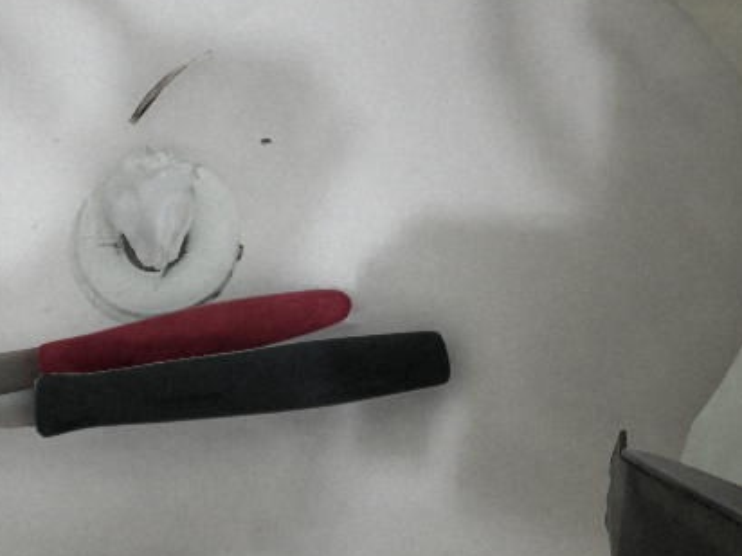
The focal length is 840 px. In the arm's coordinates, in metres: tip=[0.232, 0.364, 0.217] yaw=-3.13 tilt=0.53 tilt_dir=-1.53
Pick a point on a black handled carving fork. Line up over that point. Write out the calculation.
Black handled carving fork: at (227, 389)
Going straight down, the gripper lands at: (294, 450)
Gap right in the picture ≈ -0.019 m
Gap up in the picture ≈ 0.017 m
Picture right, in the arm's axes = (cos(yaw), sin(yaw)) = (cos(-3.13), sin(-3.13)) = (-1.000, -0.012)
Picture up, in the arm's axes = (-sin(yaw), cos(yaw)) = (0.012, -1.000)
Move = gap right × picture right + gap up × picture up = -0.019 × (-1.000, -0.012) + 0.017 × (0.012, -1.000) = (0.019, -0.017) m
New position = tip + move = (0.232, 0.364) + (0.019, -0.017) = (0.251, 0.347) m
Distance to move = √(0.019² + (-0.017)²) = 0.025 m
Already lined up (within 0.02 m)? 0.025 ≥ 0.02, so no
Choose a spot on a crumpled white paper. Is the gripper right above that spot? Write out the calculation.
Crumpled white paper: at (153, 189)
Going straight down, the gripper lands at: (294, 450)
Gap right in the picture ≈ -0.050 m
Gap up in the picture ≈ 0.086 m
Picture right, in the arm's axes = (cos(yaw), sin(yaw)) = (cos(-3.13), sin(-3.13)) = (-1.000, -0.012)
Picture up, in the arm's axes = (-sin(yaw), cos(yaw)) = (0.012, -1.000)
Move = gap right × picture right + gap up × picture up = -0.050 × (-1.000, -0.012) + 0.086 × (0.012, -1.000) = (0.051, -0.085) m
New position = tip + move = (0.232, 0.364) + (0.051, -0.085) = (0.283, 0.279) m
Distance to move = √(0.051² + (-0.085)²) = 0.099 m
Lined up (within 0.02 m)? 0.099 ≥ 0.02, so no
